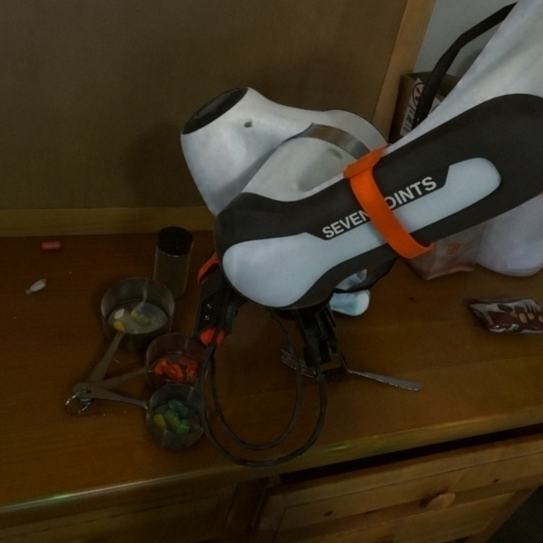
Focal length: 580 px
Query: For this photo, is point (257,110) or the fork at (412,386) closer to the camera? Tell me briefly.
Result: Point (257,110) is closer.
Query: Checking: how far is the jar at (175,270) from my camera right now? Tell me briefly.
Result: Approximately 0.711 m.
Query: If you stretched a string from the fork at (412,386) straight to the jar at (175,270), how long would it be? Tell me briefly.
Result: Just about 0.325 m.
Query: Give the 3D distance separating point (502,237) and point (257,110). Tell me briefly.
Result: Straight line: 0.580 m.
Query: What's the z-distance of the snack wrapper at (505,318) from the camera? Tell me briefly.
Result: That's 0.805 m.
